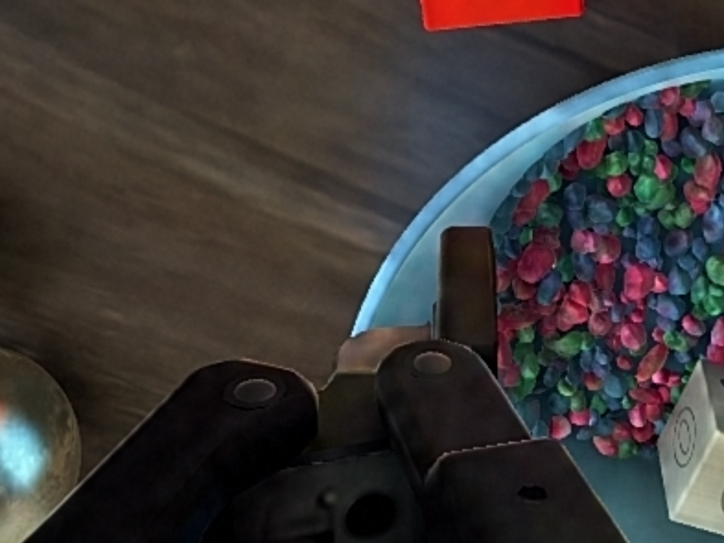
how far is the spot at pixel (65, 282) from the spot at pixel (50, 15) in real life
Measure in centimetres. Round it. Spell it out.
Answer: seven centimetres
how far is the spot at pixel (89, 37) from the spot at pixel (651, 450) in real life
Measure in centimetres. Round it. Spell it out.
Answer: eighteen centimetres
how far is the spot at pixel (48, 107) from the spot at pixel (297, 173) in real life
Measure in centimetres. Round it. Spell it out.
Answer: six centimetres
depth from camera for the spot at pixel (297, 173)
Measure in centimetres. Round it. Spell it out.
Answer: twenty-nine centimetres
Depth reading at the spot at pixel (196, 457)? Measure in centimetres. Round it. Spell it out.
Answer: eleven centimetres
